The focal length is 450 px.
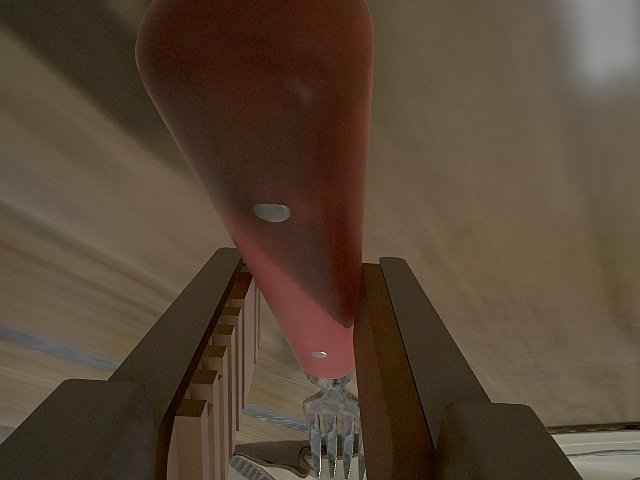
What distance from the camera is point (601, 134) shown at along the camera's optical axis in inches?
2.77

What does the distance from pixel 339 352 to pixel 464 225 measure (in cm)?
3.7

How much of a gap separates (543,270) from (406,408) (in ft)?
0.273

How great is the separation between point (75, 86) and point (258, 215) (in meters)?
0.046

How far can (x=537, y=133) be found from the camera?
0.232 ft

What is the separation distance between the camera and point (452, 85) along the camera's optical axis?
0.210 ft

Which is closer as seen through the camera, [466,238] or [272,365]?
[466,238]

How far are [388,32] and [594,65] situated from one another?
0.028m

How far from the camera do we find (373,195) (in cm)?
8.6

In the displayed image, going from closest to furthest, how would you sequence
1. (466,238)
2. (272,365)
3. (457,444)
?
1. (457,444)
2. (466,238)
3. (272,365)

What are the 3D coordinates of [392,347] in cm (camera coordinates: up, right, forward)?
(-1.1, 0.8, 4.8)

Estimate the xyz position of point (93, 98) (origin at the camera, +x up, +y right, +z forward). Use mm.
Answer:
(22, -35, 70)

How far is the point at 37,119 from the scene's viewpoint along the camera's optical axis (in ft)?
0.243

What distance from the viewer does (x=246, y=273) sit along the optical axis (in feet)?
0.200

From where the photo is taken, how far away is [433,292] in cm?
12.1

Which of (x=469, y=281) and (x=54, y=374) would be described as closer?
(x=469, y=281)

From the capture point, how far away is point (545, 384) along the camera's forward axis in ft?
0.626

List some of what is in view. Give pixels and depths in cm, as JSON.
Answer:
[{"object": "red-handled fork", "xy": [295, 100], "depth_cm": 2.9}]
